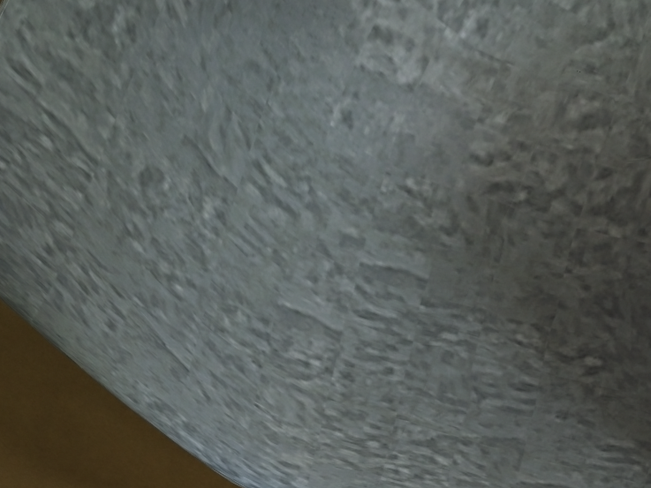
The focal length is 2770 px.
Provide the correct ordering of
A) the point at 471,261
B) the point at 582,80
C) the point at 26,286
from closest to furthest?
the point at 26,286, the point at 471,261, the point at 582,80

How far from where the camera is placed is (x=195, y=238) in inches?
27.46

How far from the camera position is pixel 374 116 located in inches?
29.84

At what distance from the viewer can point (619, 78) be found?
30.82 inches

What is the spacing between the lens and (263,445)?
67.6 cm

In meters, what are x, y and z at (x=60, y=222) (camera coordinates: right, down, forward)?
(-0.064, -0.005, 0.668)

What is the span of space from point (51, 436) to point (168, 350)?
0.380 feet

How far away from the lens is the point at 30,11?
676 mm

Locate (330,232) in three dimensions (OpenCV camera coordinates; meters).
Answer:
(0.001, -0.003, 0.728)

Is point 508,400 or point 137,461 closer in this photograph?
point 508,400

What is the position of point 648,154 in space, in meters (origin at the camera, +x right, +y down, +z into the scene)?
(0.089, -0.025, 0.761)

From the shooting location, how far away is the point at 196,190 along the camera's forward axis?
70.4 cm

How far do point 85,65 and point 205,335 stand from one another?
0.073 meters

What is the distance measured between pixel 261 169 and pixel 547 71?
0.102 metres

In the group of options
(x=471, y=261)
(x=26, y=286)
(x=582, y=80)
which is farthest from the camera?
(x=582, y=80)

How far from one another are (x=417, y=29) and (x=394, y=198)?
59 mm

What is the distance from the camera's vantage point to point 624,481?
676 millimetres

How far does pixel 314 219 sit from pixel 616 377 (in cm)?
9.1

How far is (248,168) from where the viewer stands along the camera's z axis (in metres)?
0.722

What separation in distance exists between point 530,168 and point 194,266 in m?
0.112

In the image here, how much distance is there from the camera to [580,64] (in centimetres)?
78.5

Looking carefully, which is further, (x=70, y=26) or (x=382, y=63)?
(x=382, y=63)
